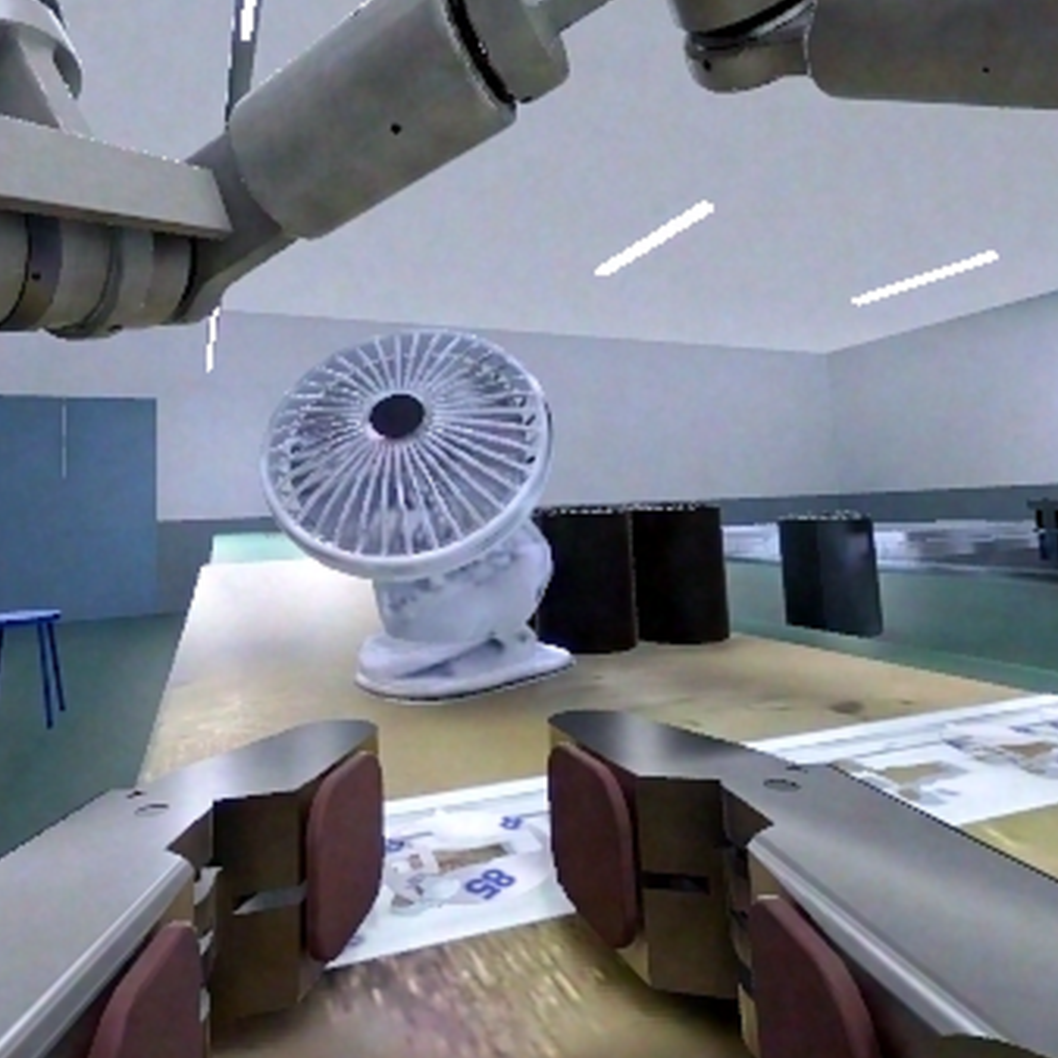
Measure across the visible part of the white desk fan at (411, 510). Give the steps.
Physical size ≈ 18.8 cm
Endpoints: (395, 331), (430, 703)
Size in pixels = √((430 − 395)² + (703 − 331)²) = 374 px
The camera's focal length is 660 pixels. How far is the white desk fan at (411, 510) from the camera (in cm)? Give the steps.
Depth = focal length × physical size / size in pixels = 660 × 18.8 / 374 = 33.2 cm
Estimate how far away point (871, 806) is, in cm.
9.2
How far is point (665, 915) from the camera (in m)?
0.108
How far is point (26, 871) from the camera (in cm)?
8.1
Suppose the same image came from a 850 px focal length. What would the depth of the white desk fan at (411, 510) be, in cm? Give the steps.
Depth = focal length × physical size / size in pixels = 850 × 18.8 / 374 = 42.7 cm
